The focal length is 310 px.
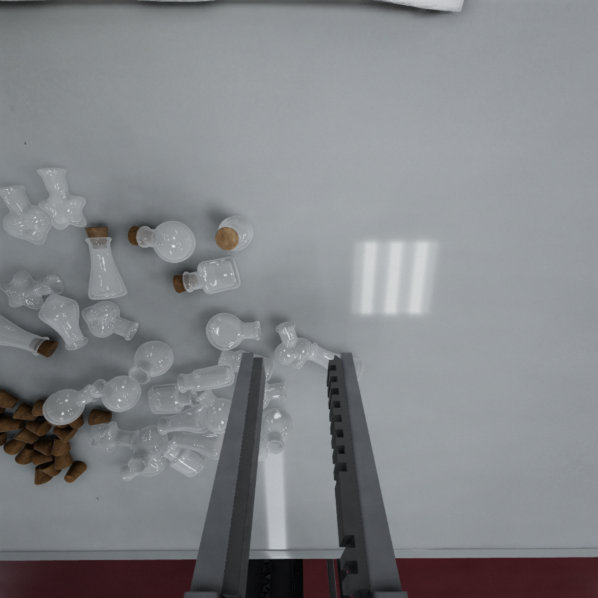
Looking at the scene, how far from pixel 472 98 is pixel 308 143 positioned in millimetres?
71

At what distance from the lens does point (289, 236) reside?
0.148 meters

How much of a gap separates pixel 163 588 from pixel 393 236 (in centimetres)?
190.0

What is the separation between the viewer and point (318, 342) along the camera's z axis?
0.166m

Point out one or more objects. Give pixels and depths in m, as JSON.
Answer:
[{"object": "small clear bottle", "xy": [55, 205], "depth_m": 0.133}, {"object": "stoppered clear bottle", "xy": [107, 273], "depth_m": 0.143}, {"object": "small round bottle", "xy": [148, 357], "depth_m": 0.151}, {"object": "tube bottle", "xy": [214, 374], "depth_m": 0.161}, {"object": "small corked square bottle", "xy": [209, 280], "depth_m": 0.145}]

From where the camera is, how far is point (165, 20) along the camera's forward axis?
12.1cm

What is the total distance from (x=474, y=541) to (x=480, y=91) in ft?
0.897

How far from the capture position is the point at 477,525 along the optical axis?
21.1 centimetres

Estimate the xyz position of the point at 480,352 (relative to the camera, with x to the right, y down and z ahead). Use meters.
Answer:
(0.099, 0.029, 0.169)

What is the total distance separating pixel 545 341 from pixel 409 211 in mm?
106

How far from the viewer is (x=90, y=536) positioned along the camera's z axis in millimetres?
213

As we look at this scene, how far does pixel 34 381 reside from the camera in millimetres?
173

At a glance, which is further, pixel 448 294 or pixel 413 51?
pixel 448 294

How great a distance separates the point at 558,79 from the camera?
0.128m

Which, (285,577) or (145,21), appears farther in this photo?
(285,577)

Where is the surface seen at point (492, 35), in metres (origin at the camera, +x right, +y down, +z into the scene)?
(0.077, -0.105, 0.123)

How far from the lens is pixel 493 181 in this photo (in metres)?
0.141

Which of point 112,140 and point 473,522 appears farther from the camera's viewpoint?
point 473,522
